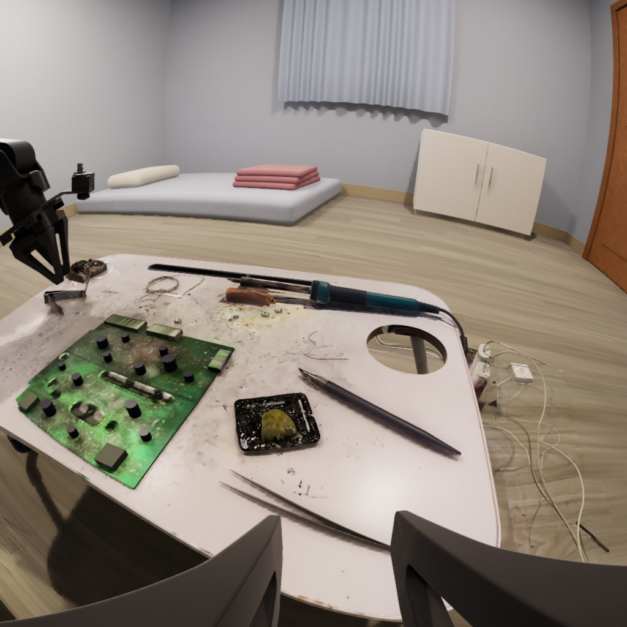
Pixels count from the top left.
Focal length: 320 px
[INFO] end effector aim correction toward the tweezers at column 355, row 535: Right 18 millimeters, then down 71 millimeters.
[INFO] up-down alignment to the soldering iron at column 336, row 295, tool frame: Up 73 millimeters.
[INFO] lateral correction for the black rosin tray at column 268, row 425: Left.
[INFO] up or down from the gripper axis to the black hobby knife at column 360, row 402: Down.
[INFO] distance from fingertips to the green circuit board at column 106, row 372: 264 millimeters.
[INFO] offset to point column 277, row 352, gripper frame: Left 39 millimeters, then up 16 millimeters, then forward 227 millimeters.
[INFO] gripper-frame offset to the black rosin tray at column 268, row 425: Left 37 millimeters, then down 23 millimeters, then forward 141 millimeters.
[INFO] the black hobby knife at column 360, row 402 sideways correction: Right 30 millimeters.
